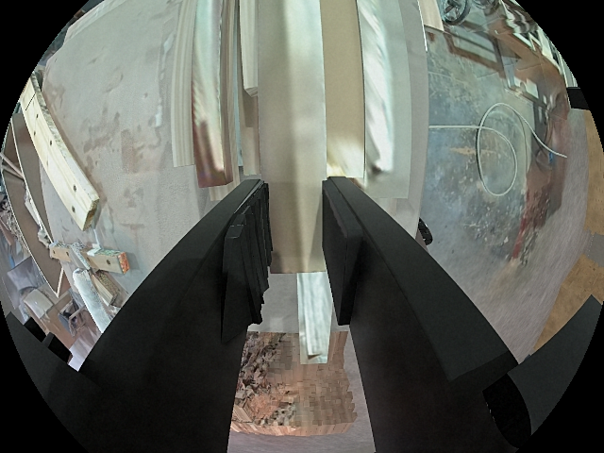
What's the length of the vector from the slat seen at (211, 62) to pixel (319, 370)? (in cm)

Approx. 136.2 cm

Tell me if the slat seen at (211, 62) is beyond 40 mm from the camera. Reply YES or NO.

YES

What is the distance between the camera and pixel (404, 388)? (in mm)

Approx. 18 mm

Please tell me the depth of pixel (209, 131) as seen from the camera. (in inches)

Approx. 4.6 in

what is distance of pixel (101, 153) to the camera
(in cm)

Approx. 17.3 cm

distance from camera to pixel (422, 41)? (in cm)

Approx. 14.3 cm

